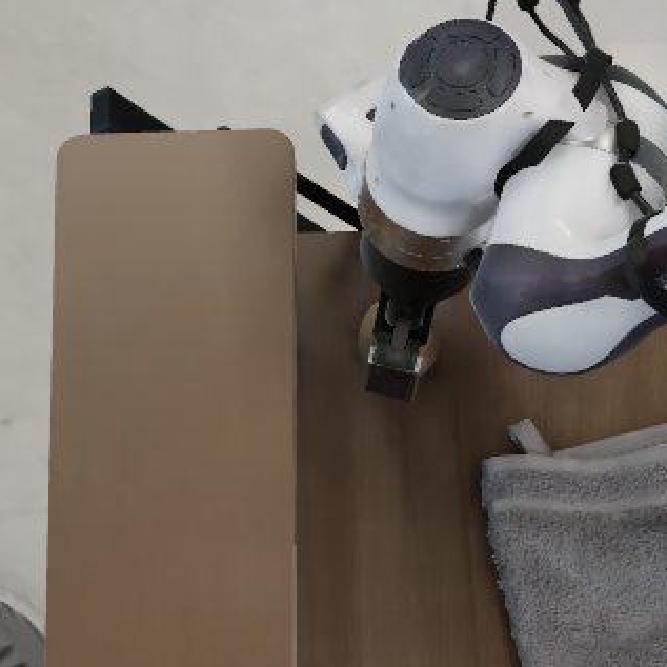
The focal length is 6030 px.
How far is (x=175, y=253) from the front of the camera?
3.697 meters

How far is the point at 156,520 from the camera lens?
11.836ft

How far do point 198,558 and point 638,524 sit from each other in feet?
0.967

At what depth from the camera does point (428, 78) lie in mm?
3477

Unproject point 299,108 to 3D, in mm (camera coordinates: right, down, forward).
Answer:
(-26, -176, 4731)

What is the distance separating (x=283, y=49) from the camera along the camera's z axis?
4.758m

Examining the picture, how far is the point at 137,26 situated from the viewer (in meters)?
4.775

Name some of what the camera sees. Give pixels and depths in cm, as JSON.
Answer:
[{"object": "grey cloth", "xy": [613, 625], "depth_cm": 368.6}]

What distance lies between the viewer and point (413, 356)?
3.670 metres

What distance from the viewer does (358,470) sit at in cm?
376.3

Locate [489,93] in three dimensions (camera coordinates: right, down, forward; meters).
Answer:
(0.090, -0.138, 3.469)

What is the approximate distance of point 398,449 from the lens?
3.770m

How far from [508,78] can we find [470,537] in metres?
0.380
